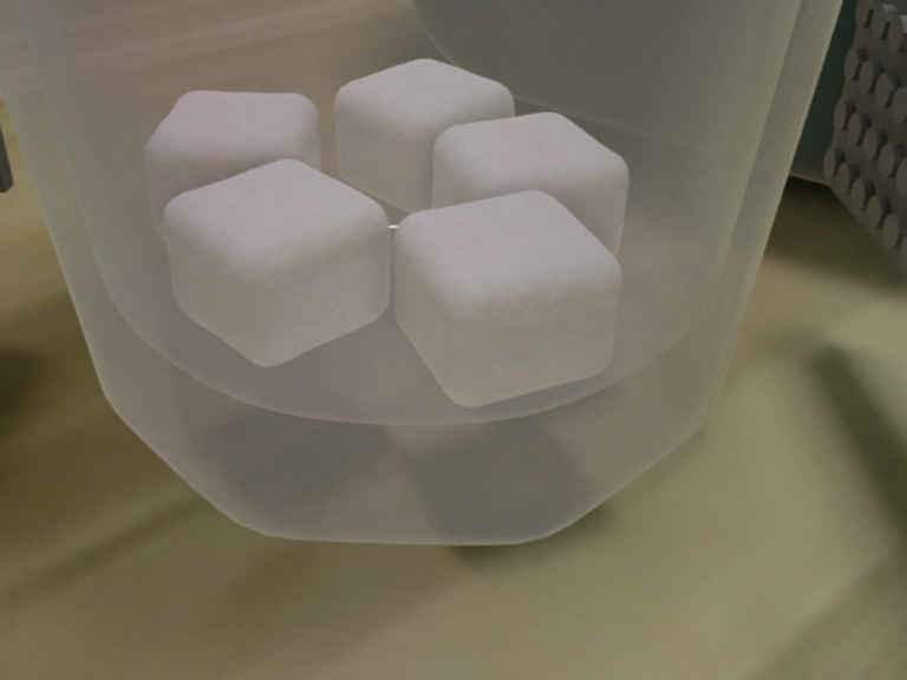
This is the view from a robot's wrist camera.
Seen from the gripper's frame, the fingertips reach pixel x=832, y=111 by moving 5.4 centimeters right, 1.3 centimeters down and 1.5 centimeters forward.
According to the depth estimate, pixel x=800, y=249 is 13.9 centimeters from the camera.
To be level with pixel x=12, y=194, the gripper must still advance 2.5 centimeters.
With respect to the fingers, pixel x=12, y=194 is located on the left.
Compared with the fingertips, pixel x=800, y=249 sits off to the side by 5.1 centimeters right.
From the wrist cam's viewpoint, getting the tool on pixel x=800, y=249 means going down.
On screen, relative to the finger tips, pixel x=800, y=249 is lower.
